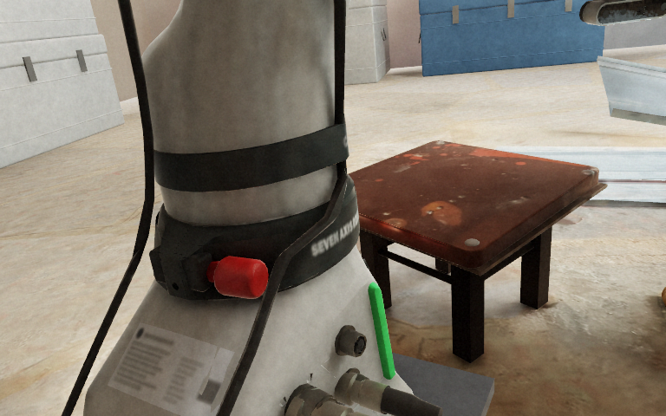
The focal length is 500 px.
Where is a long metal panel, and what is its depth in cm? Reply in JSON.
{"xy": [630, 149], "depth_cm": 133.3}
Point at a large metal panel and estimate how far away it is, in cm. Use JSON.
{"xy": [640, 90], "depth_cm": 53.1}
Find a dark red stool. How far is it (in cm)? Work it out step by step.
Location: (409, 194)
Endpoints: (354, 171), (549, 273)
Apparent size = sqrt((549 - 354)^2 + (273 - 171)^2) = 220 px
True size: about 31.4 cm
Depth = focal length * true size / apparent size = 500 * 31.4 / 220 = 71.4 cm
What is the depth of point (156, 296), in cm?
27.4
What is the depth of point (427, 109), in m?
2.157
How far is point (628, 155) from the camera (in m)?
1.269
